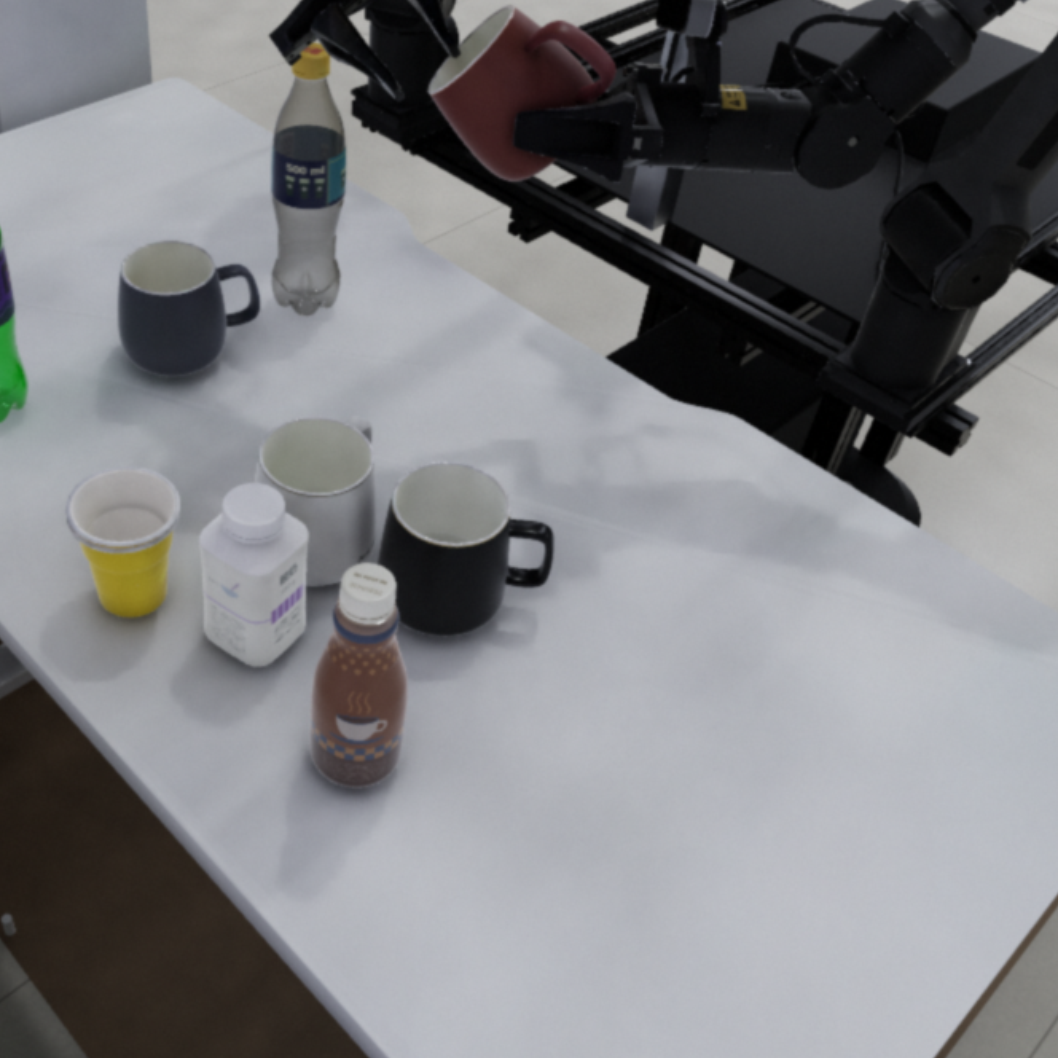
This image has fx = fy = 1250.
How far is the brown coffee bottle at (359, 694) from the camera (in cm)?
74.2
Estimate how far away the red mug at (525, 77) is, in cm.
82.3
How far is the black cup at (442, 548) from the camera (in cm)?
87.2
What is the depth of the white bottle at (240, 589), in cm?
84.2
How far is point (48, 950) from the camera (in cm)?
142.2
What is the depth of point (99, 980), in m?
1.399
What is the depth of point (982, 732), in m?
0.837
